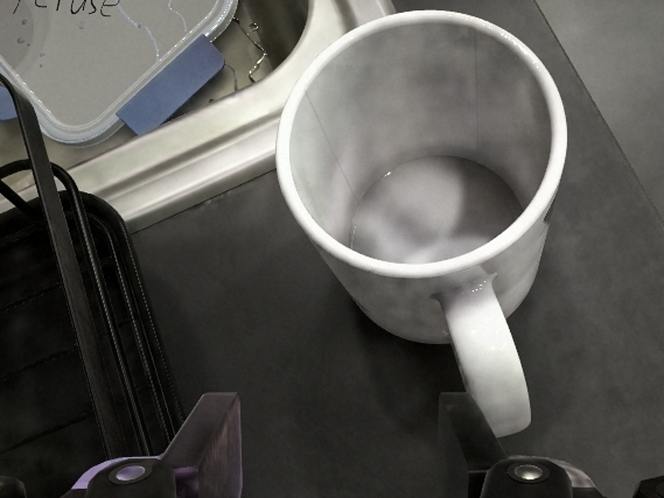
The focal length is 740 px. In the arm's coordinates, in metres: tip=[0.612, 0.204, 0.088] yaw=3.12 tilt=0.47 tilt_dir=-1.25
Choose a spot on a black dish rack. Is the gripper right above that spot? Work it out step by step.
Black dish rack: pixel (107, 425)
Where the gripper would land: (412, 461)
Gap right in the image ≈ -0.066 m
Gap up in the image ≈ 0.006 m
Image right, in the arm's axes = (cos(yaw), sin(yaw)) = (cos(3.12), sin(3.12)) = (-1.000, 0.022)
Image up, in the arm's axes = (-sin(yaw), cos(yaw)) = (-0.022, -1.000)
Move = gap right × image right + gap up × image up = -0.066 × (-1.000, 0.022) + 0.006 × (-0.022, -1.000) = (0.066, -0.007) m
Target = tip + move = (0.612, 0.204) + (0.066, -0.007) = (0.678, 0.197) m
Distance to move = √(0.066² + (-0.007)²) = 0.066 m
Lined up (within 0.02 m)? 0.066 ≥ 0.02, so no
